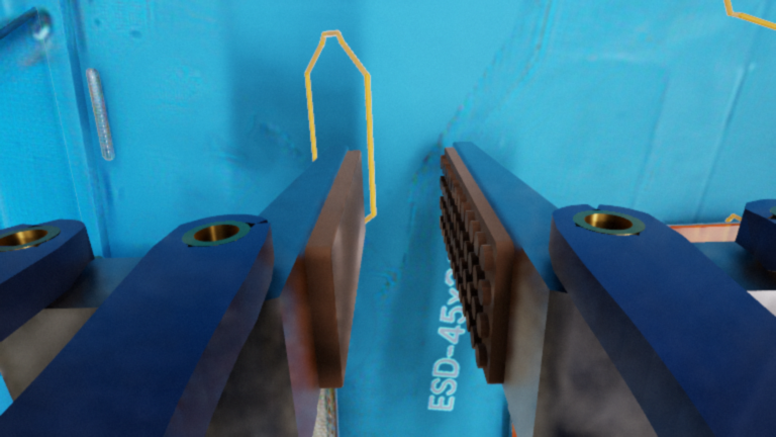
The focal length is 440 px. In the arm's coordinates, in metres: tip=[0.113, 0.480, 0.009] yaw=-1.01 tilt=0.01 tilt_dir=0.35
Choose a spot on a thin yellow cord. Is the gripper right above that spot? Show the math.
Thin yellow cord: at (736, 14)
Going straight down, the gripper lands at: (399, 162)
Error right in the picture ~ 0.085 m
Error up in the picture ~ 0.036 m
Picture right, in the arm's axes = (cos(yaw), sin(yaw)) = (cos(-1.01), sin(-1.01)) = (0.532, -0.847)
Picture up, in the arm's axes = (-sin(yaw), cos(yaw)) = (0.847, 0.532)
Move = error right * picture right + error up * picture up = 0.085 * (0.532, -0.847) + 0.036 * (0.847, 0.532) = (0.076, -0.053) m
Target = tip + move = (0.113, 0.480) + (0.076, -0.053) = (0.189, 0.427) m
Distance to move = sqrt(0.076**2 + (-0.053)**2) = 0.093 m
Lined up (within 0.02 m)? 0.093 >= 0.02, so no
